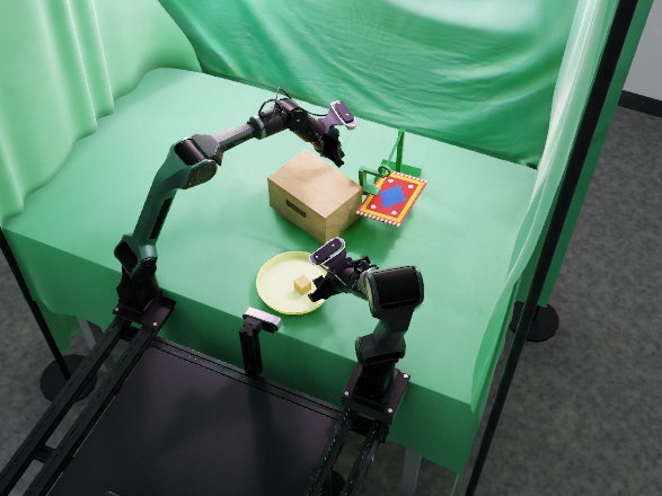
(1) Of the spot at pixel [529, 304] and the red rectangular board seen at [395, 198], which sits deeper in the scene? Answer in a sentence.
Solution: My answer is the red rectangular board seen at [395, 198].
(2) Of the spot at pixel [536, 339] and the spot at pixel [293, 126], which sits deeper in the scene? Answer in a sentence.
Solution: My answer is the spot at pixel [536, 339].
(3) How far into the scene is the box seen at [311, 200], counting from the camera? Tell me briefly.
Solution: Around 2.07 m.
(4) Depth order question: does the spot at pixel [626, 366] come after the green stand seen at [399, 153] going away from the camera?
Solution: Yep.
